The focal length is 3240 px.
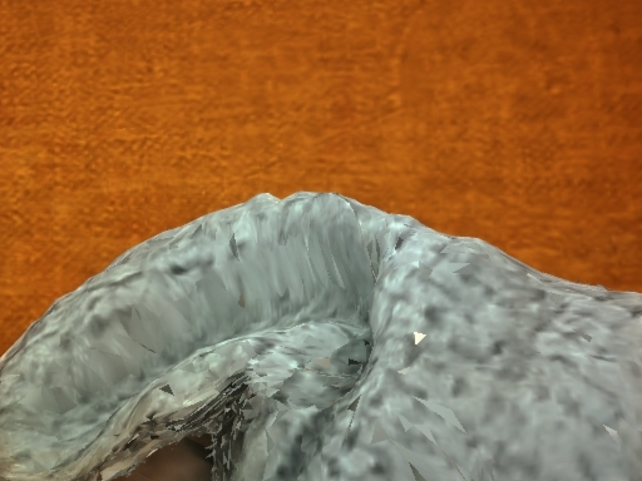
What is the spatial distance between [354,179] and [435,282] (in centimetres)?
11.3

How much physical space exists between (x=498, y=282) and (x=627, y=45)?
0.133 metres

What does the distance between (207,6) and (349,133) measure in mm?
48

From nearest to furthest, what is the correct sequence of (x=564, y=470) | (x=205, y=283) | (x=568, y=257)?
(x=564, y=470), (x=205, y=283), (x=568, y=257)

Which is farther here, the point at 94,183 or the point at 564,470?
the point at 94,183

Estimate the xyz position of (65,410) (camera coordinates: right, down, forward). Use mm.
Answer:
(-48, 32, 605)

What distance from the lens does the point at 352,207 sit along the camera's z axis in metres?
0.584

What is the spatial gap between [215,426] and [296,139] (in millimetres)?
126

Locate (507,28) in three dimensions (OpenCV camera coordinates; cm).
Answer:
(4.0, -4.5, 69.1)

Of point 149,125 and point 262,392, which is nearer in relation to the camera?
point 262,392

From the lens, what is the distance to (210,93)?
2.262ft

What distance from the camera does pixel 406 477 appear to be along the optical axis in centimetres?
54.3

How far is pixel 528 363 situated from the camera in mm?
552

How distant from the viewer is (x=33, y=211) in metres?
0.677

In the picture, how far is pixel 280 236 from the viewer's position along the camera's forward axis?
1.946 feet

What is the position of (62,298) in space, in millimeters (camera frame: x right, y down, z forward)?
(-49, 11, 620)

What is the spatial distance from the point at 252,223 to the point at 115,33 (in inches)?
4.63

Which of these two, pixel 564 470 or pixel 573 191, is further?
pixel 573 191

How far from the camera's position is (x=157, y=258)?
60.3 centimetres

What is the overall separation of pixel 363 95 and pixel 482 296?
5.10 inches

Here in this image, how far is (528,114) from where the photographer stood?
0.677 meters

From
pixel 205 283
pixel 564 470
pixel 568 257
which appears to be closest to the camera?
pixel 564 470

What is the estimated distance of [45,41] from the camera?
703mm
